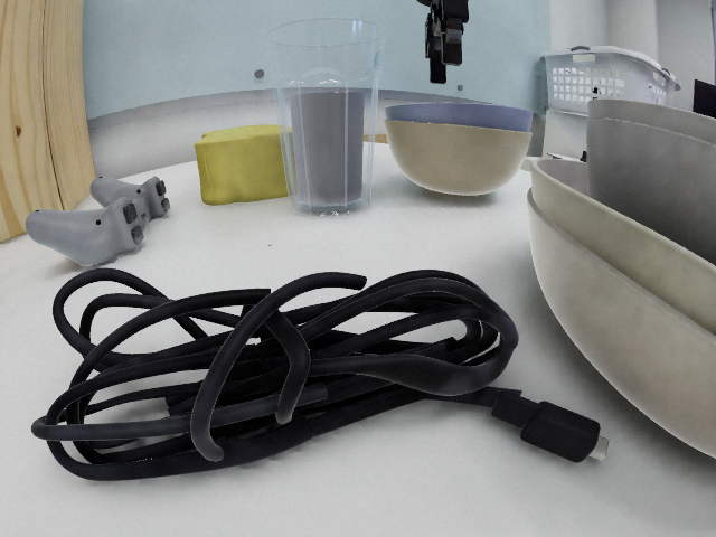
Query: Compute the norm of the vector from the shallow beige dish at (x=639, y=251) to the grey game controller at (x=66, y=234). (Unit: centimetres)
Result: 28.7cm
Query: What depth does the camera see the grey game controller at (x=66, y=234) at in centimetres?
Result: Its depth is about 15.6cm.
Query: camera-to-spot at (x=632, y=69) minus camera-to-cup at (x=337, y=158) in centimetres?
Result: That's about 52.2cm.
